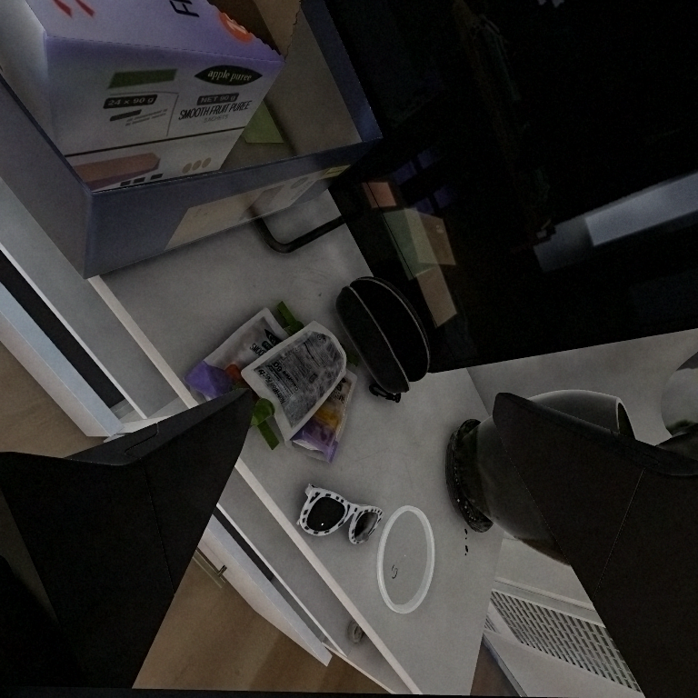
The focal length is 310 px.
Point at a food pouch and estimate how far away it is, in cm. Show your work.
Pixel: (295, 363)
Edges: (270, 349), (315, 411)
Size in the image = √((315 - 270)² + (411 - 349)²) = 77 px
True size ≈ 7.8 cm
Depth = focal length · true size / size in the image = 310 · 7.8 / 77 = 31.4 cm
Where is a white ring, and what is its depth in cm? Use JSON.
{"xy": [405, 562], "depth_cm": 40.6}
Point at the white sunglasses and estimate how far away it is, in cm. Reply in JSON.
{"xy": [319, 506], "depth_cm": 30.5}
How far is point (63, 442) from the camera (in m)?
0.63
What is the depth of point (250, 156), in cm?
33.7
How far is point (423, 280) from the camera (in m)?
0.39
